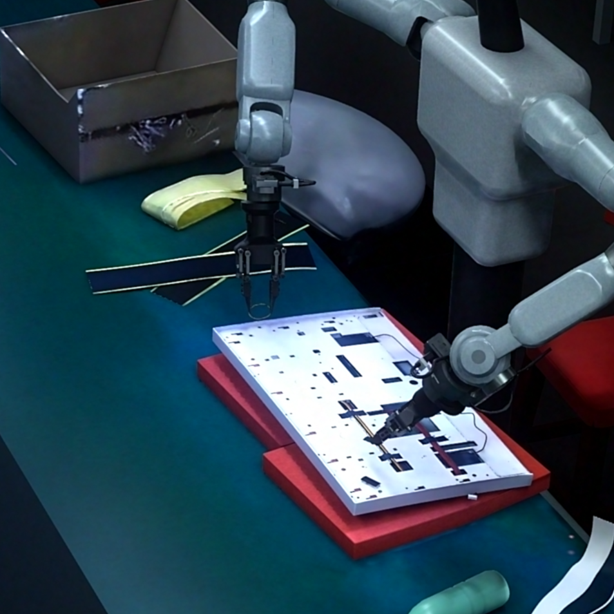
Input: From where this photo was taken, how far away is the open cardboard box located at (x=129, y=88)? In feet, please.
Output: The camera is separated from the open cardboard box located at (x=129, y=88) by 15.6 feet.
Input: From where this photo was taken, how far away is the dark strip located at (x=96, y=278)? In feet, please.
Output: The camera is separated from the dark strip located at (x=96, y=278) by 14.7 feet.
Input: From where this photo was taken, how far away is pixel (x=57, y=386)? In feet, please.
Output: The camera is separated from pixel (x=57, y=386) by 13.7 feet.
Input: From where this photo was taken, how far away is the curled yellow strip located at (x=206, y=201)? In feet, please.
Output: The camera is separated from the curled yellow strip located at (x=206, y=201) by 15.7 feet.
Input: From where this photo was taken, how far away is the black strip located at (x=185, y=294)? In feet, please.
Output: The camera is separated from the black strip located at (x=185, y=294) by 14.6 feet.
